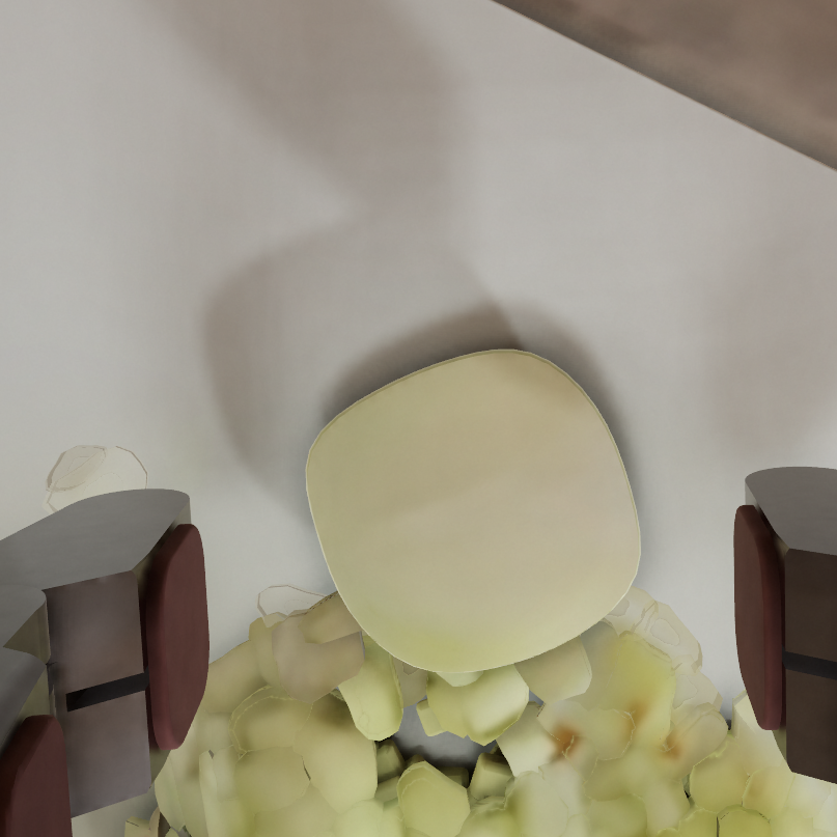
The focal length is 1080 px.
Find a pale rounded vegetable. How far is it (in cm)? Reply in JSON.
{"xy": [451, 563], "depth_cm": 22.6}
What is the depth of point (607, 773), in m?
0.233
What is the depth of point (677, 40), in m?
0.247
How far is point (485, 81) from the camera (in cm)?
23.8
